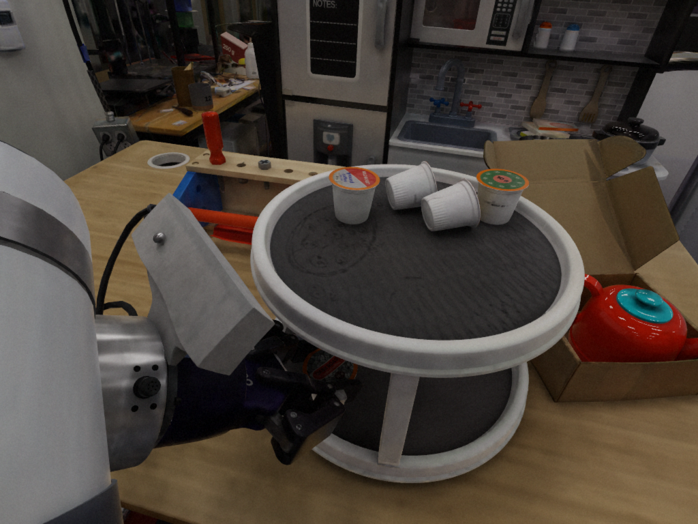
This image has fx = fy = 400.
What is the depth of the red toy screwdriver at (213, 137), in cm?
59.6
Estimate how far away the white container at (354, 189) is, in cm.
41.4
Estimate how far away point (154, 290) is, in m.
0.240
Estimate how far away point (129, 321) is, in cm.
22.9
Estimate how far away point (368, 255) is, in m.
0.367
